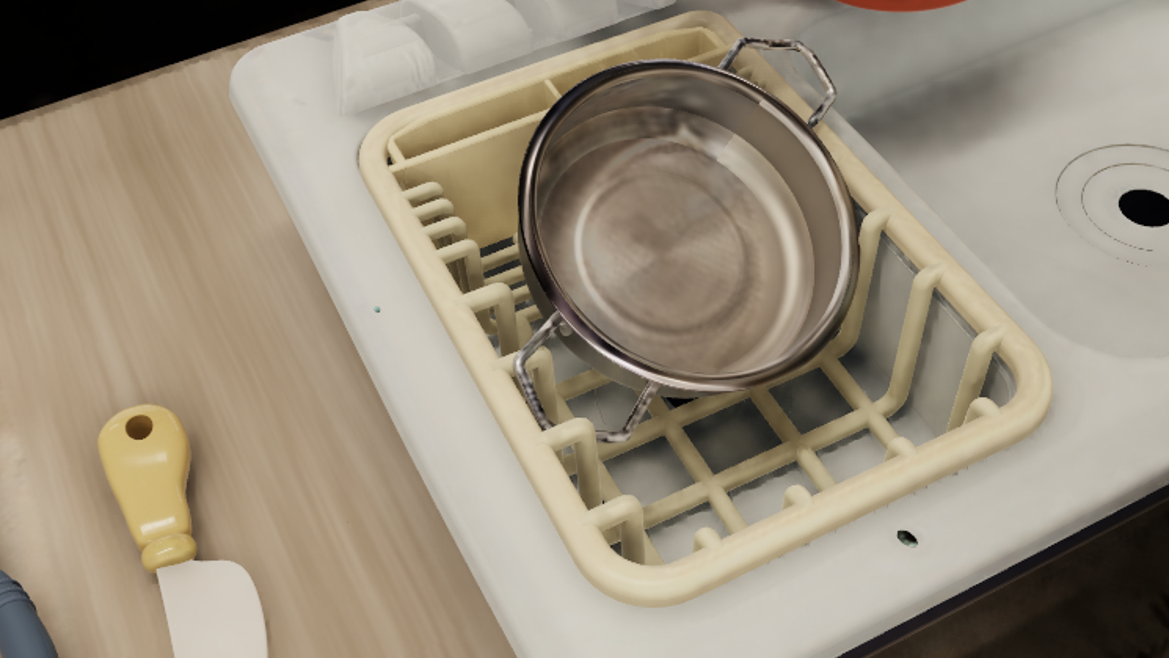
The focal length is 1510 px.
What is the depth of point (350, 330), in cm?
41.8
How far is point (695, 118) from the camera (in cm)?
46.3
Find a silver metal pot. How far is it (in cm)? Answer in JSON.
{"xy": [724, 252], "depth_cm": 45.1}
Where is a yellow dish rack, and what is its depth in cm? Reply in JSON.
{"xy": [471, 178], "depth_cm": 46.3}
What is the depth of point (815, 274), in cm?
44.8
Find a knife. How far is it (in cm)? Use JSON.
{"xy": [151, 511], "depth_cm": 45.4}
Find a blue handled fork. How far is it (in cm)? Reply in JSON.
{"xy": [0, 605], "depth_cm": 42.3}
